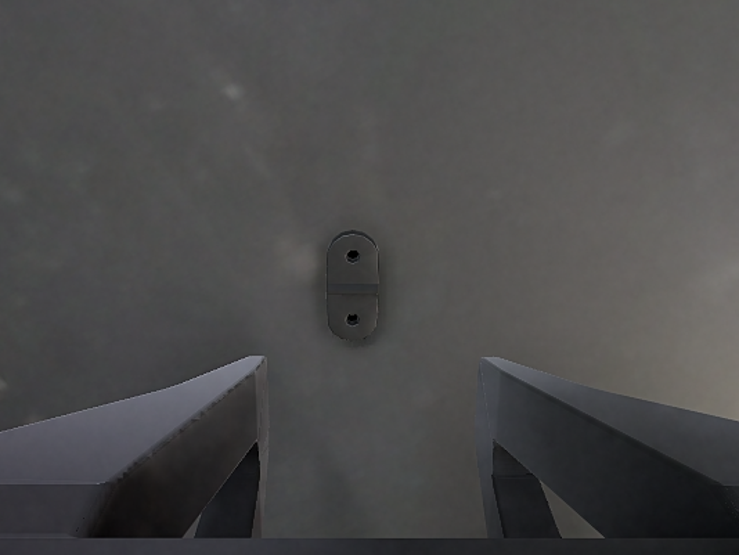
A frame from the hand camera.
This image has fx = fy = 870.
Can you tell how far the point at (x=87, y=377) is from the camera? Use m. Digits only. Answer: 0.177
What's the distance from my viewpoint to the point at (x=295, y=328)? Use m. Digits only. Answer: 0.175
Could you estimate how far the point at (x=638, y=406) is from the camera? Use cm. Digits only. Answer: 8.4
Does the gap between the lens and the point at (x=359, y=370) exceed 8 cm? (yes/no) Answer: yes
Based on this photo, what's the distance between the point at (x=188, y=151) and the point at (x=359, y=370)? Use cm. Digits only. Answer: 5.6
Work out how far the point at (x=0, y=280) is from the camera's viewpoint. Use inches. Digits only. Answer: 6.6
